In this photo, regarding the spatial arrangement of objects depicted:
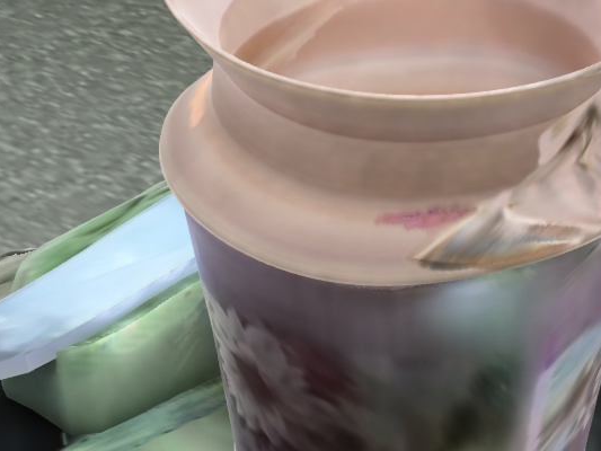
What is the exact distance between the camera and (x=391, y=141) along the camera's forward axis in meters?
0.70

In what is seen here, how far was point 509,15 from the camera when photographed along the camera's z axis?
2.713ft

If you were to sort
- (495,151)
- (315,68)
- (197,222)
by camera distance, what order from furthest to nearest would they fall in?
1. (315,68)
2. (197,222)
3. (495,151)

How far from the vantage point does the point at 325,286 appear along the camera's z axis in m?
0.73

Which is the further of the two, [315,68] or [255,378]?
[315,68]

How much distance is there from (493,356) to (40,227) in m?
1.18

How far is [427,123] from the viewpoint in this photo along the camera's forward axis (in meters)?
0.69

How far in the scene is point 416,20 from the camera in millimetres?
836

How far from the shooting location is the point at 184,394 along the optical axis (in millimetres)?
894

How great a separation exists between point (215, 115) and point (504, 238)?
10.9 centimetres

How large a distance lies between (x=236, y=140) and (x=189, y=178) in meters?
0.02

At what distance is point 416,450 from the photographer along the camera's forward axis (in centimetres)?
77.0

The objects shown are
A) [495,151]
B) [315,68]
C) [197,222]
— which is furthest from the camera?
[315,68]

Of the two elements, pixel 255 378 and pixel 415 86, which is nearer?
pixel 255 378

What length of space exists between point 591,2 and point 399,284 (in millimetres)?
142

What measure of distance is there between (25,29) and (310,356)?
1.51 metres

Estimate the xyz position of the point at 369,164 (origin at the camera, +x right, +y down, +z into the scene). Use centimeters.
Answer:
(2.2, -1.9, 70.8)

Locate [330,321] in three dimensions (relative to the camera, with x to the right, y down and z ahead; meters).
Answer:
(0.010, 0.032, 0.737)

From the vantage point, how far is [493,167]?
71.2 cm

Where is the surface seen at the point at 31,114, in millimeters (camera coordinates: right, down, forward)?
(-248, -102, 2066)

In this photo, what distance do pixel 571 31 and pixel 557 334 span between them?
0.12 m

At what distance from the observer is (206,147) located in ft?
2.46

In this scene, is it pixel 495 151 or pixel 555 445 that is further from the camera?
pixel 555 445
